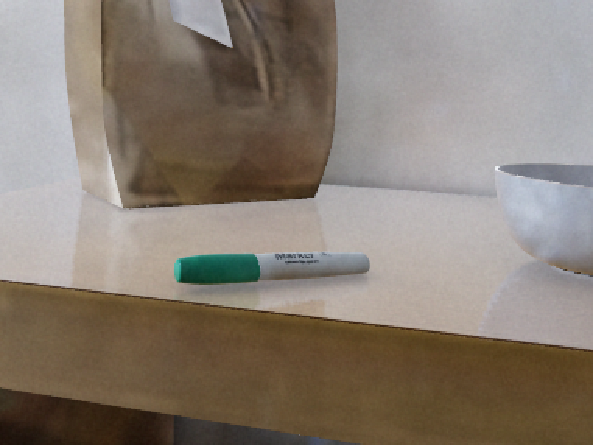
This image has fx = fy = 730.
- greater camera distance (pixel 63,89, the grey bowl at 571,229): pixel 63,89
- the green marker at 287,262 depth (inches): 19
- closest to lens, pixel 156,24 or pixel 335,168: pixel 156,24
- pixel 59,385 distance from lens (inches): 18
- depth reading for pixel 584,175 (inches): 25
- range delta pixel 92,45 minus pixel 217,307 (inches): 14
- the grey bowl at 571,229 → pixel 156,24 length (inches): 19
